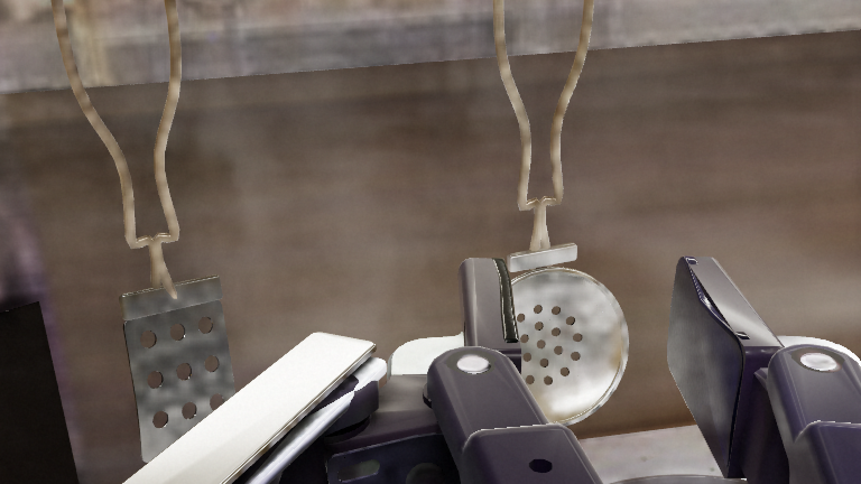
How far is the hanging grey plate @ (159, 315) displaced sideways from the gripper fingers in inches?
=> 3.7 left
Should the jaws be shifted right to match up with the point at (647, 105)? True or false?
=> True.
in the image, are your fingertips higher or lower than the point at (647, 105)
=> Lower.
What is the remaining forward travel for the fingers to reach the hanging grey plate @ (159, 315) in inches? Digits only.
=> 2.2
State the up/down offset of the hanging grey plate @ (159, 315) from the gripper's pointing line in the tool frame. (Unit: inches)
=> 1.2 down
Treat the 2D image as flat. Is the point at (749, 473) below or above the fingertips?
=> Below.
